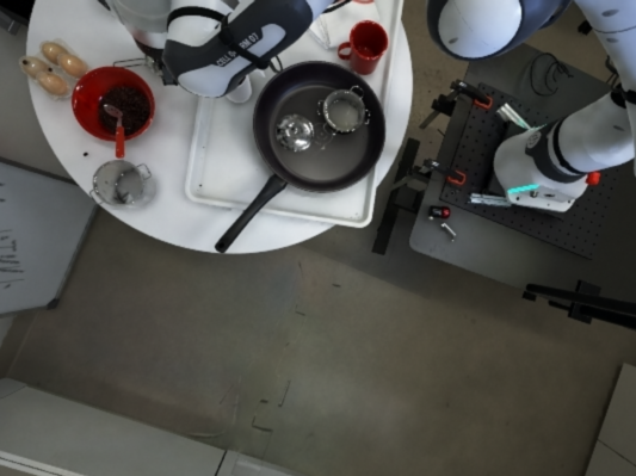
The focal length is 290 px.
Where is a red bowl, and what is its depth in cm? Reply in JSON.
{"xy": [97, 87], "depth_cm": 65.4}
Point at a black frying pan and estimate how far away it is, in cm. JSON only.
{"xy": [328, 160], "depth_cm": 74.2}
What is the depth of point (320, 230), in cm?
74.9
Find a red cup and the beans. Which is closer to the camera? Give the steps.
Red cup: pixel (359, 45), depth ~ 75.1 cm
Beans: pixel (142, 116), depth ~ 67.4 cm
Comparison: 67.4 < 75.1
Closer to the camera: beans
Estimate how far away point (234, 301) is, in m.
1.42
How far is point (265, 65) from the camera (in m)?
0.39
